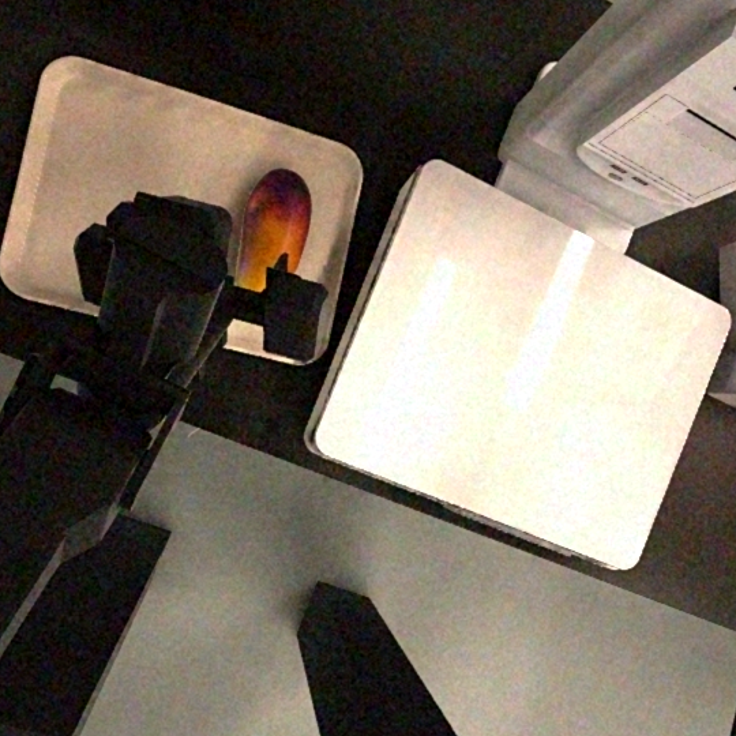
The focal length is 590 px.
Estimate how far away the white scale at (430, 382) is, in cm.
57.9
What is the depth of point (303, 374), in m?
0.624
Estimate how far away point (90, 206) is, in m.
0.572
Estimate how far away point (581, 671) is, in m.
1.621
